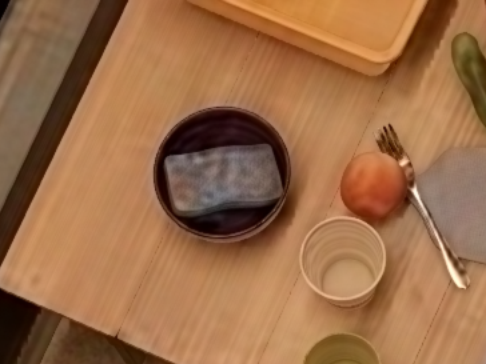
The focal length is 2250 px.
[request] Judging by the image, how wide do you think the orange ball located at <370, 184> is? (in centimeters) Just the number.
[reply] 7
[request] I want to know how far the steel fork located at <459, 280> is from the camera. (in centimeters) Just the number.
[reply] 235
[request] How far is it from the blue sponge located at <226, 176> over to the orange ball located at <370, 184>? (in centimeters) Just the number.
[reply] 15
[request] Grasp planning: width of the blue sponge located at <226, 176>? (in centimeters) Just the number.
[reply] 7
[request] Looking at this picture, how long is the blue sponge located at <226, 176>? (in centimeters) Just the number.
[reply] 12
